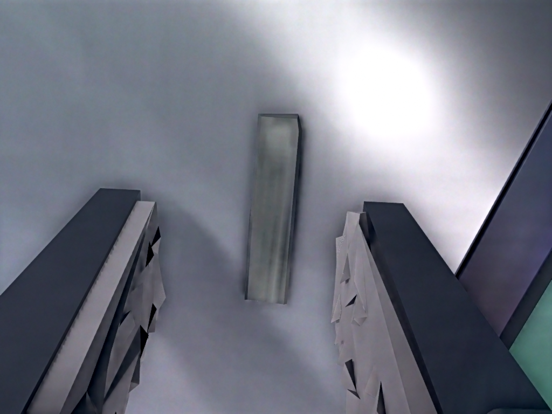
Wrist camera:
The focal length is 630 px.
Q1. Tell me the distance from the camera to the small gray strip at pixel column 266, row 213. No need to be exact.
A1. ~8cm.

Q2. Give me the range from the camera to the surface at column 381, row 8. No need to be exact.
A2. ~7cm.

Q3. From where the camera sits, does the surface at column 322, row 395 lie nearer than the surface at column 402, row 268?
A3. No.

Q4. Please estimate how far the small gray strip at pixel column 266, row 213 lies from the surface at column 381, row 8. No need to be exact.
A4. ~3cm.

